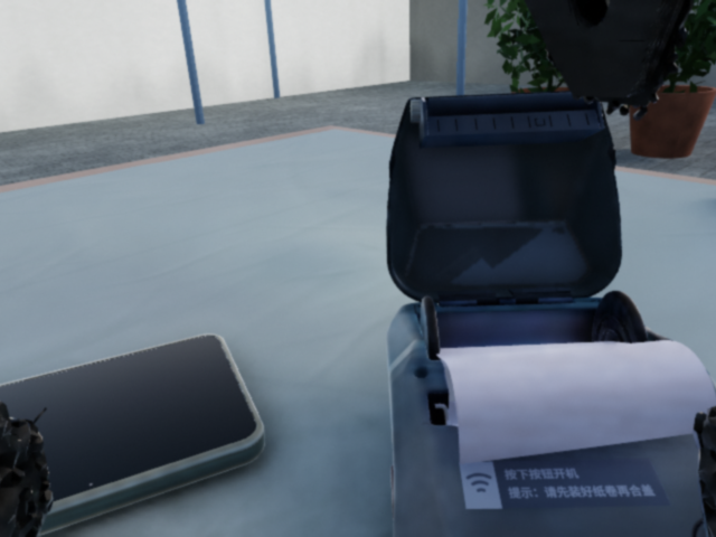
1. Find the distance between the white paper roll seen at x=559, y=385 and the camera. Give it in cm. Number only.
12.2
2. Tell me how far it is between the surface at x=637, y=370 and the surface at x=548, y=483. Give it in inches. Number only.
1.3
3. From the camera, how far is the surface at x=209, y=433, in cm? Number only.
18.0
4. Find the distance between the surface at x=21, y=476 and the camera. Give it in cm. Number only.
7.1
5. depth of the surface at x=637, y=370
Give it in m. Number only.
0.123
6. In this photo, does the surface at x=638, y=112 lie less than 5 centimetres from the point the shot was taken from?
Nope
